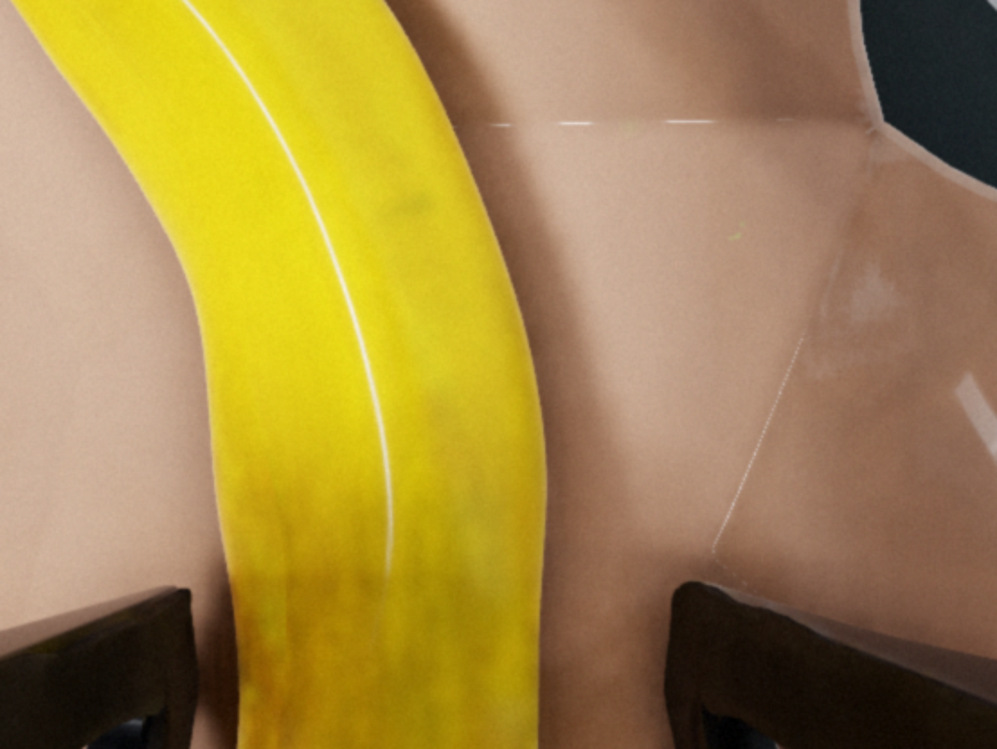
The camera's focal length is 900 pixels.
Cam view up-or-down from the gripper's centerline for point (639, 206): Up.
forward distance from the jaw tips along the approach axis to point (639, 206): 2.2 centimeters.
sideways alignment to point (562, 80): Right: 1.5 centimeters.
